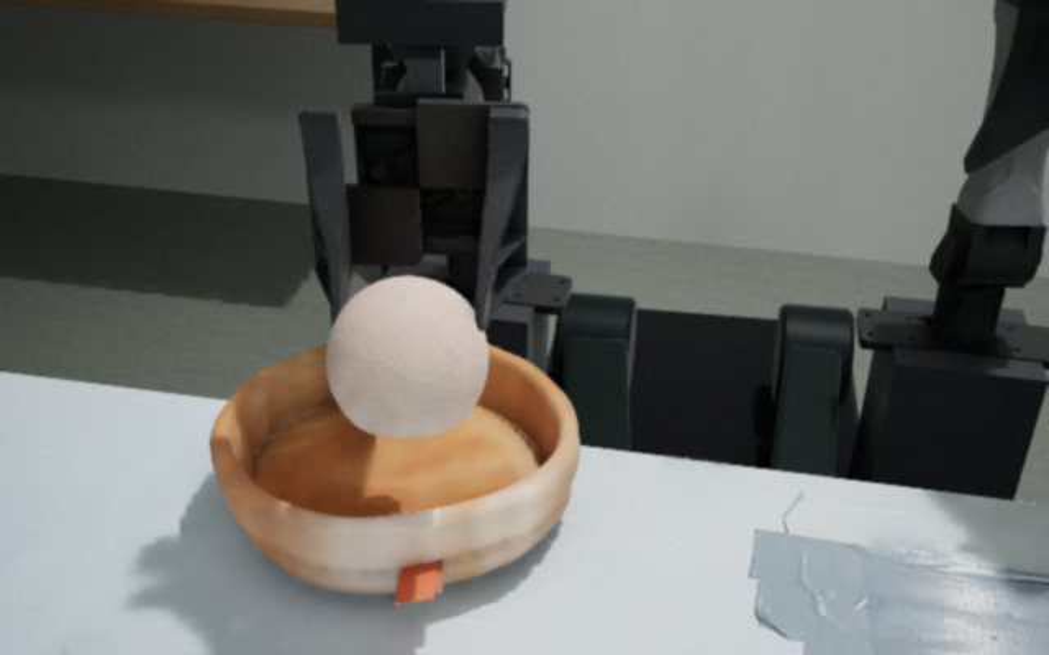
the pale pinkish sphere distance to camera (centimetres) = 57
the pale pinkish sphere grip opening (centimetres) = 8
